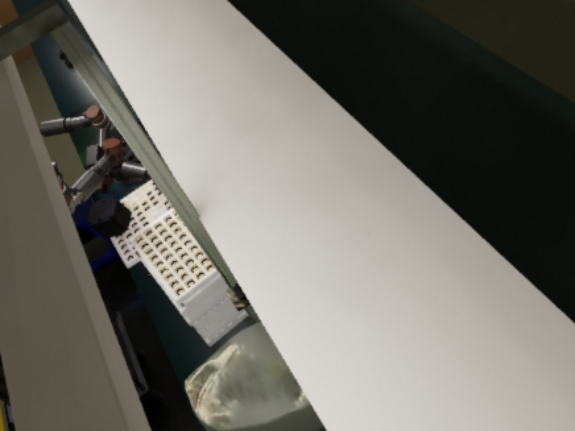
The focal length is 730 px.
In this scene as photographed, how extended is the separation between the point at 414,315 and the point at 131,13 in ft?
5.921

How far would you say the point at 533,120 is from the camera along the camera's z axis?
231.1 cm

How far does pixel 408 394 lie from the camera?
129.9 cm

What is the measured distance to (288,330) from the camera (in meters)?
1.489

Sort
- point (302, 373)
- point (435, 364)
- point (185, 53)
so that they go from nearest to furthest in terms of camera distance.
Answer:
point (435, 364) < point (302, 373) < point (185, 53)

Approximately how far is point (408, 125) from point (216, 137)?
2.590ft

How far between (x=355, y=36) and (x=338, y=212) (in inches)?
59.56

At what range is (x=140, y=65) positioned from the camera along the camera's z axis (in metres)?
2.429

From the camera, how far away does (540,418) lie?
3.894 ft

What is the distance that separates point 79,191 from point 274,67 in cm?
67.4

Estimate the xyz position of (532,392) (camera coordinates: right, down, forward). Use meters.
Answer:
(0.409, 0.295, 1.221)

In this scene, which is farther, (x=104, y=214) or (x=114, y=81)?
(x=114, y=81)

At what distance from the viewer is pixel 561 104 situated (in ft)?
7.590

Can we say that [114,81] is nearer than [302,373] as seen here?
No

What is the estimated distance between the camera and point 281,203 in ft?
5.720

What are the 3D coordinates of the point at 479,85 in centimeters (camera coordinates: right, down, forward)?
(66.1, -44.9, 251.3)

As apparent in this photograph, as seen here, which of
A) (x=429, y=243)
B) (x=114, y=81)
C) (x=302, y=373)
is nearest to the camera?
(x=302, y=373)

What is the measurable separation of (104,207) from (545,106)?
153.9 cm

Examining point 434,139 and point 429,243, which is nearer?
point 429,243

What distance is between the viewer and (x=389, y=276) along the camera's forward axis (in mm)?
1486

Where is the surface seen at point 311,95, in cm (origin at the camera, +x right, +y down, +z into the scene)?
(6.6, -32.5, 198.2)

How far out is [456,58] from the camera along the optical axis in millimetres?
2649

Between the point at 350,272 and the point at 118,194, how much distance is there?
5.063 feet
